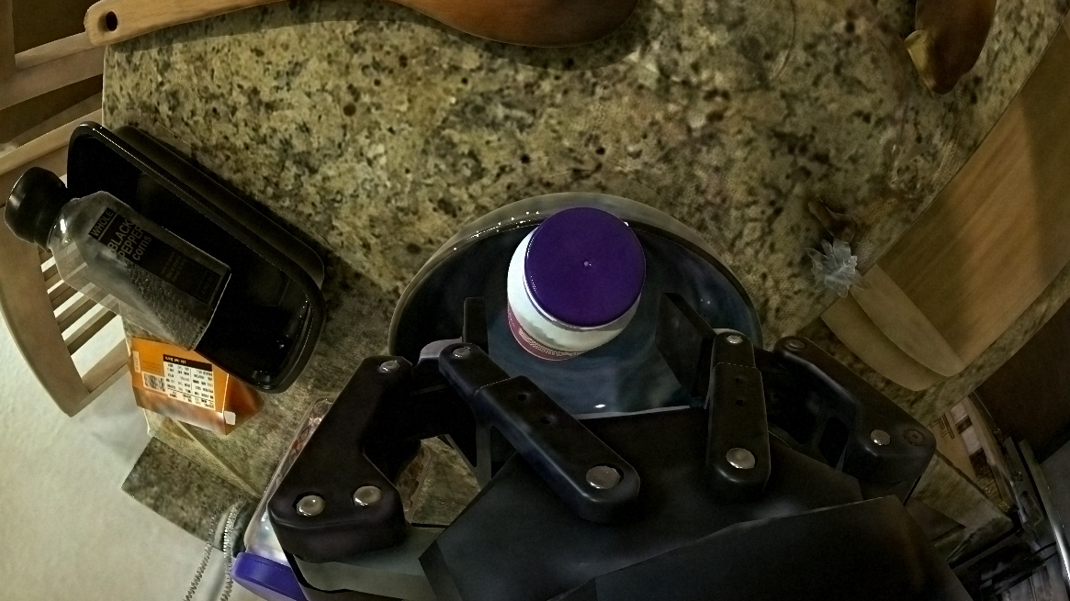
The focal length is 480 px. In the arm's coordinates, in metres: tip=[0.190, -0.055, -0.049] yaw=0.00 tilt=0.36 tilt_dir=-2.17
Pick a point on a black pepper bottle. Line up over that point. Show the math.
Black pepper bottle: at (114, 252)
Where the gripper would land: (577, 246)
Offset right in the image ~ -0.279 m
Offset up in the image ~ -0.015 m
Image right, in the arm's axes = (cos(yaw), sin(yaw)) = (cos(0.00), sin(0.00)) = (1.000, 0.000)
Image up, in the arm's axes = (-sin(yaw), cos(yaw)) = (0.000, 1.000)
Move = offset right * image right + offset up * image up = -0.279 * (1.000, 0.000) + (-0.015) * (0.000, 1.000) = (-0.279, -0.015) m
Goal = tip + move = (0.190, -0.055) + (-0.279, -0.015) = (-0.089, -0.070) m
Distance to move = sqrt((-0.279)**2 + (-0.015)**2) = 0.279 m
Lined up already (within 0.02 m)? 0.279 >= 0.02, so no
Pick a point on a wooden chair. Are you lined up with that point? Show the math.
Wooden chair: at (36, 69)
Where the gripper would land: (577, 246)
Offset right in the image ~ -0.419 m
Offset up in the image ~ 0.110 m
Image right, in the arm's axes = (cos(yaw), sin(yaw)) = (cos(0.00), sin(0.00)) = (1.000, 0.000)
Image up, in the arm's axes = (-sin(yaw), cos(yaw)) = (0.000, 1.000)
Move = offset right * image right + offset up * image up = -0.419 * (1.000, 0.000) + 0.110 * (0.000, 1.000) = (-0.419, 0.110) m
Goal = tip + move = (0.190, -0.055) + (-0.419, 0.110) = (-0.229, 0.055) m
Distance to move = sqrt((-0.419)**2 + 0.110**2) = 0.433 m
Lined up (within 0.02 m)? 0.433 >= 0.02, so no
